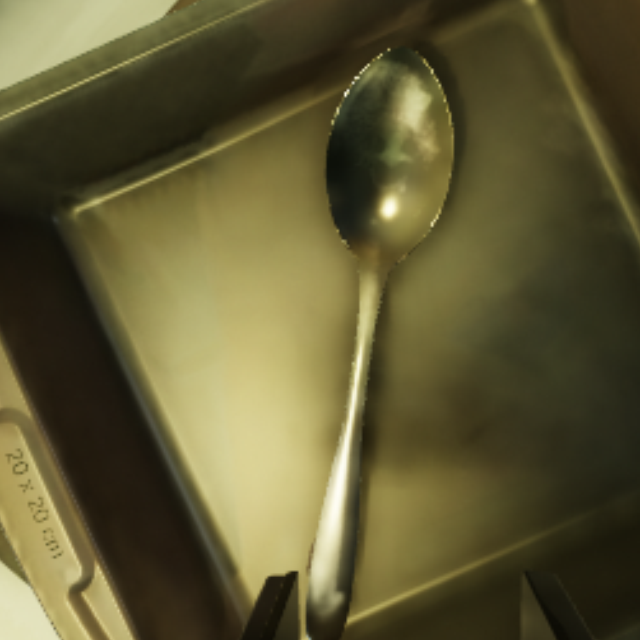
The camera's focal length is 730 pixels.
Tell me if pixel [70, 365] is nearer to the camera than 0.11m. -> Nope.
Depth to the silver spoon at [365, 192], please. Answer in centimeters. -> Its depth is about 24cm.
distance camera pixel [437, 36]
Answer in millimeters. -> Estimated at 241mm.
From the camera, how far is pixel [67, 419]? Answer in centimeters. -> 22cm.
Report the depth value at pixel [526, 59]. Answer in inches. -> Maybe 9in.
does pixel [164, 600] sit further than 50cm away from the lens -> Nope.
